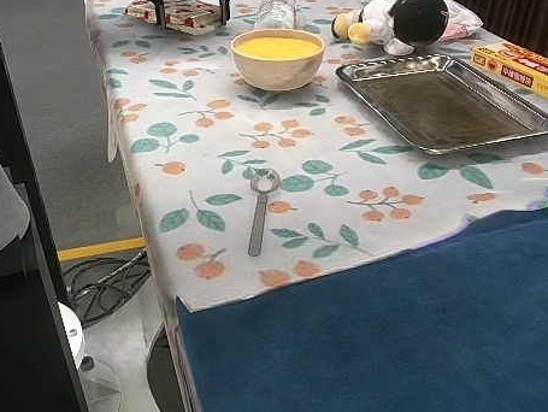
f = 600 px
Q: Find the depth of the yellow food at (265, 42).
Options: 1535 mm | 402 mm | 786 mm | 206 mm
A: 786 mm
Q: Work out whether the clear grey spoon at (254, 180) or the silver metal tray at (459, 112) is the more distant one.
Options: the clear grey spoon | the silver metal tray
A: the silver metal tray
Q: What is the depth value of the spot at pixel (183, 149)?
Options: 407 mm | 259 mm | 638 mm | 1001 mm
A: 638 mm
